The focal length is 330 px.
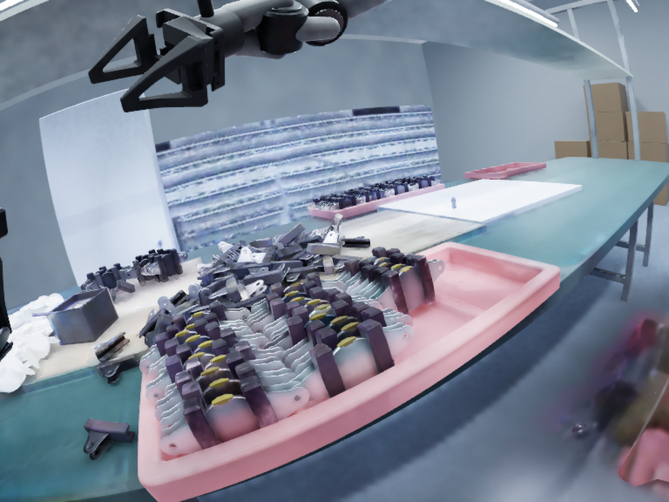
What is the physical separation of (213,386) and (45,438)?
256 mm

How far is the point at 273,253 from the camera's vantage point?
582 mm

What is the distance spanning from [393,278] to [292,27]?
0.953 ft

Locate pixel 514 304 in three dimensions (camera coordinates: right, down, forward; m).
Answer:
(0.183, 0.055, 0.294)

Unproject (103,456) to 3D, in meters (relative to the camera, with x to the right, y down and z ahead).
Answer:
(-0.216, 0.191, 0.207)

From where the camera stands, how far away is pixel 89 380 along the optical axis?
1.085ft

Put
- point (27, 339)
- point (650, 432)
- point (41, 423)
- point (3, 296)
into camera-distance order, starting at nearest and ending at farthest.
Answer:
1. point (3, 296)
2. point (41, 423)
3. point (27, 339)
4. point (650, 432)

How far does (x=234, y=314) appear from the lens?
351 mm

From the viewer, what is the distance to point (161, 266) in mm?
648

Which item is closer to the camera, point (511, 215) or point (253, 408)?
point (253, 408)

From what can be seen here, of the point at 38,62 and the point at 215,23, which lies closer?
the point at 215,23

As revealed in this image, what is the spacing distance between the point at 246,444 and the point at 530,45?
58.03 inches

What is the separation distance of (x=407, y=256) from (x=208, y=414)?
0.929ft

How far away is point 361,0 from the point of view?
305 mm

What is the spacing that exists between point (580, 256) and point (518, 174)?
1125 mm

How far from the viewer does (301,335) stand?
28.5 centimetres

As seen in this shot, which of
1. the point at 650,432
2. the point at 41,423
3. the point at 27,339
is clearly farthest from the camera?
the point at 650,432

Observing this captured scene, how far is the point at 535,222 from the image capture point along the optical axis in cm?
63.5

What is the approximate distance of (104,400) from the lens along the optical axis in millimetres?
290

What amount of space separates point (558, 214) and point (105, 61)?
2.895 feet

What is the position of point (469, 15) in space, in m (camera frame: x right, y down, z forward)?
(0.378, -0.662, 0.692)

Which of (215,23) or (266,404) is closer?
(266,404)

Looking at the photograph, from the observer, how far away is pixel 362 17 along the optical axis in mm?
693
